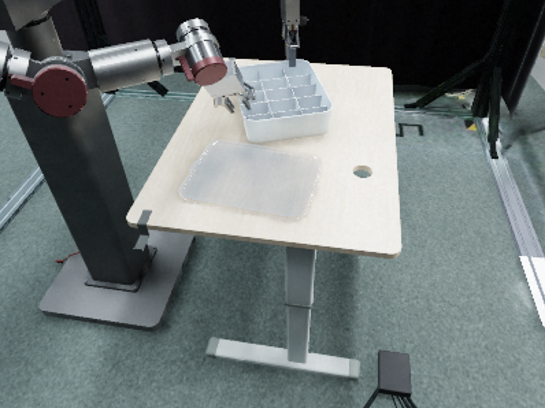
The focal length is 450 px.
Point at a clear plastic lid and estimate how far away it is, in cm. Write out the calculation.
Pixel: (267, 188)
Edges: (189, 168), (318, 189)
Size in the image = sqrt((318 - 189)**2 + (189 - 168)**2) = 131 px
True size ~ 32.2 cm
Distance = focal length * true size / size in the image = 450 * 32.2 / 131 = 110.6 cm
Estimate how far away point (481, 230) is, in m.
1.73
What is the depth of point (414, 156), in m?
2.08
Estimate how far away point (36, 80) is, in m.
0.63
